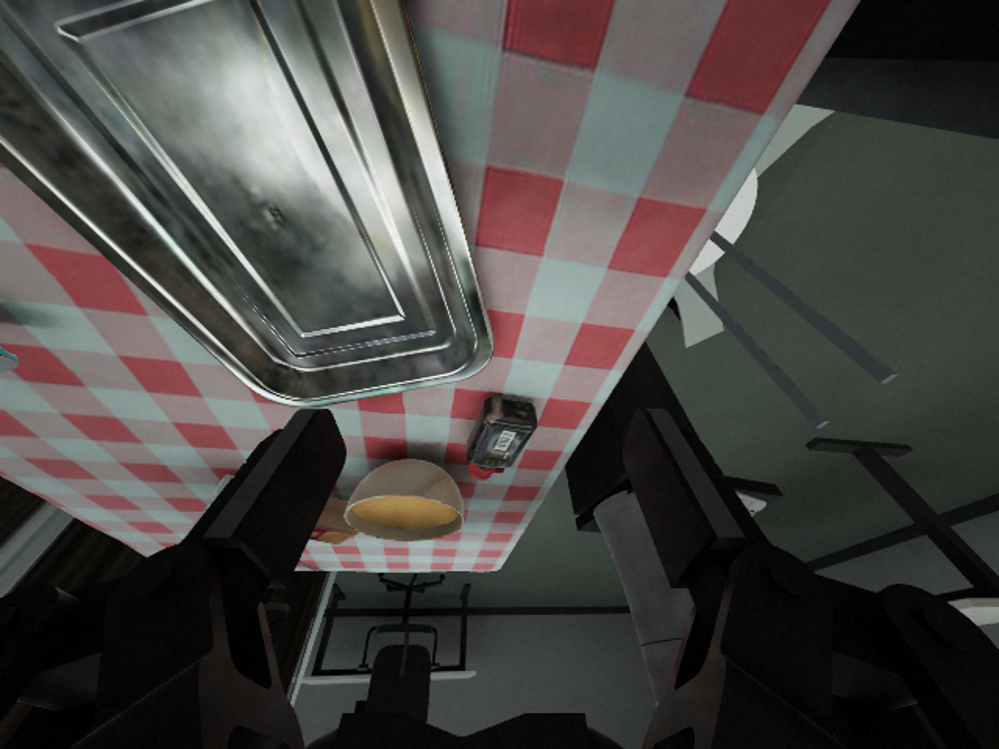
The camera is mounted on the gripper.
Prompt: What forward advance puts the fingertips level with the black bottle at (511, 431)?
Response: 11.4 cm

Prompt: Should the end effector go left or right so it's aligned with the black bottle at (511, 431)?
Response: right

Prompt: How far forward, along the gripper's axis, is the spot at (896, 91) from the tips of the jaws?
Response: 27.7 cm

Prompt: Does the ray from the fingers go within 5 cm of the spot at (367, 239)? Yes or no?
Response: no

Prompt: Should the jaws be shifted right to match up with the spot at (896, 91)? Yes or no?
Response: yes

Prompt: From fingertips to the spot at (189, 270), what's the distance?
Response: 20.5 cm

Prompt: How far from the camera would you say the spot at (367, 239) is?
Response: 17.8 cm

